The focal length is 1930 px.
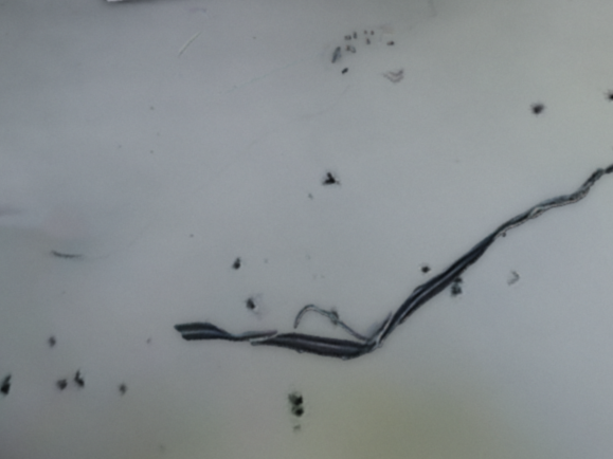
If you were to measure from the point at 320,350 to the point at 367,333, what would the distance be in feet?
0.15

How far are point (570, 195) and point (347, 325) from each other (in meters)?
0.24

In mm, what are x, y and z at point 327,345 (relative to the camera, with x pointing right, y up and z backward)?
(19, -106, -1769)

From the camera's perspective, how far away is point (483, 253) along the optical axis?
5.865 ft

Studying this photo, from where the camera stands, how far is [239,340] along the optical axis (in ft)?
5.85

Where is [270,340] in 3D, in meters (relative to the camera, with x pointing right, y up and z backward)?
(-0.033, -0.102, -1.778)

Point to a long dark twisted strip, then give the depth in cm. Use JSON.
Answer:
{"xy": [450, 274], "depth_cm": 178.1}

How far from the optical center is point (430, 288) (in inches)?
70.00

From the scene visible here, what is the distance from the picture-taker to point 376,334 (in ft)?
5.80

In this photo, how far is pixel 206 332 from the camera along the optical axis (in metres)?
1.79

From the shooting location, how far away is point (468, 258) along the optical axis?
70.26 inches

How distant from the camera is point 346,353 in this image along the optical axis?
176.3 cm

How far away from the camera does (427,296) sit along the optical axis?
177.5 centimetres
